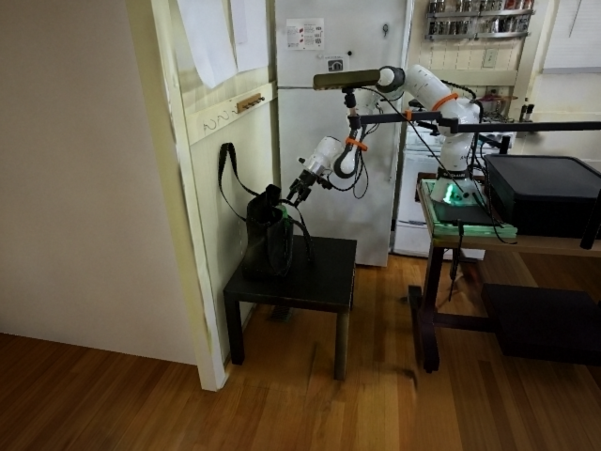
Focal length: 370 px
So how far away from us is the black tote bag at (266, 237) in this picture? No need to be exact.
Along the camera's viewing axis, the black tote bag at (266, 237) is 1.5 metres out.

So how far away from us is the surface at (166, 290) in this picture? No need to be exact.
Along the camera's viewing axis, the surface at (166, 290) is 1.6 metres out.

So how far away from us is the leaflet at (311, 34) in this picture? No need to be exact.
Along the camera's viewing axis, the leaflet at (311, 34) is 2.0 metres out.

So how far away from us is the large paper sheet at (214, 38) in this picture? No need to be exact.
Along the camera's viewing axis, the large paper sheet at (214, 38) is 1.3 metres out.

So how far away from us is the surface at (407, 31) in this picture? No need to be exact.
Along the camera's viewing axis, the surface at (407, 31) is 1.8 metres out.

So how far away from us is the surface at (505, 159) in this picture? No need to be exact.
Along the camera's viewing axis, the surface at (505, 159) is 1.7 metres out.

